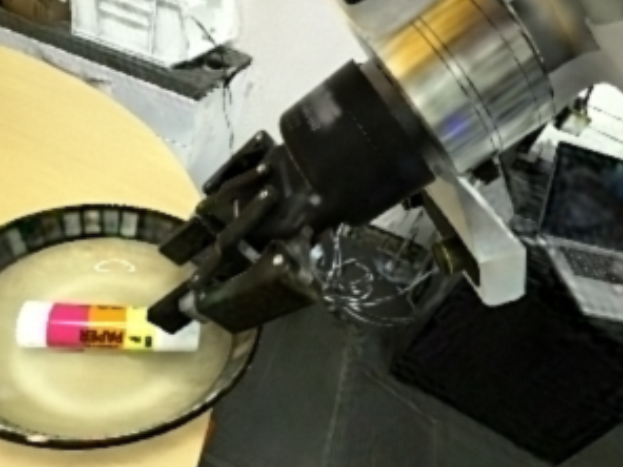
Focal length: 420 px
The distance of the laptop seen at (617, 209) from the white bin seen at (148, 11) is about 52.2 in.
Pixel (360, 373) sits 51.4 in from the camera.
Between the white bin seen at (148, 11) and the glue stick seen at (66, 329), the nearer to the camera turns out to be the glue stick.
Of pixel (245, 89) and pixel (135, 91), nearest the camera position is pixel (135, 91).
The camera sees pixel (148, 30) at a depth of 44.9 in.
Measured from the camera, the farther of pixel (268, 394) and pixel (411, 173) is pixel (268, 394).
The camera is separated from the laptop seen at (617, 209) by 44.9 in.
